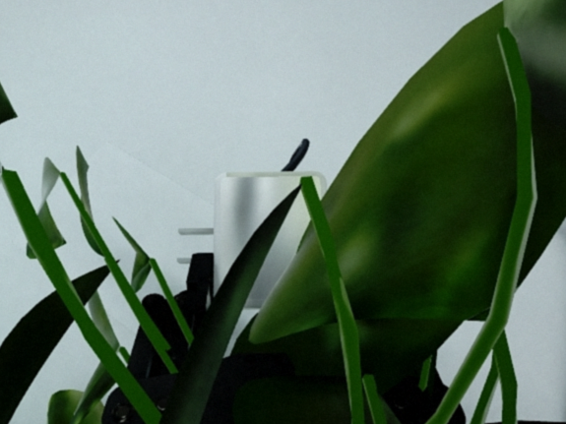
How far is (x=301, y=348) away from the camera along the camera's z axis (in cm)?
12.2

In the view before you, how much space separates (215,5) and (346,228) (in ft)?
1.37

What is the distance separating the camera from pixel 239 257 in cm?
4.8

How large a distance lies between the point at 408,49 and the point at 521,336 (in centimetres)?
27.0

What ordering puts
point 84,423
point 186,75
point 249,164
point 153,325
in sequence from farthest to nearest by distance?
point 186,75 → point 249,164 → point 84,423 → point 153,325

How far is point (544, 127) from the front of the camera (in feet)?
0.22

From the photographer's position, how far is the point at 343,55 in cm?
42.1

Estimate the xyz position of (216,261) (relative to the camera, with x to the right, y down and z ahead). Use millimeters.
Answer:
(-26, 19, 167)

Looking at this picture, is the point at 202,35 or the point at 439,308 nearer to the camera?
the point at 439,308

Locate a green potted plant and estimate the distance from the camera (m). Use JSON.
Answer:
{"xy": [455, 246], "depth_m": 0.072}

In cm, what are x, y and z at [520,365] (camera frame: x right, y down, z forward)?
(15.9, 10.3, 30.9)

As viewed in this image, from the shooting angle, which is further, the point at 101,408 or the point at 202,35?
the point at 202,35

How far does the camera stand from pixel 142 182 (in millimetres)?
353

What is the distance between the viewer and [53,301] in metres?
0.14

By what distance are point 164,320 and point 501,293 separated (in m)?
0.11

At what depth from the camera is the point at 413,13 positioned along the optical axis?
1.470 ft

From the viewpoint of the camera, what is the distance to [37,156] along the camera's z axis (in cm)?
36.0

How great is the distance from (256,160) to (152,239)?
0.11 meters
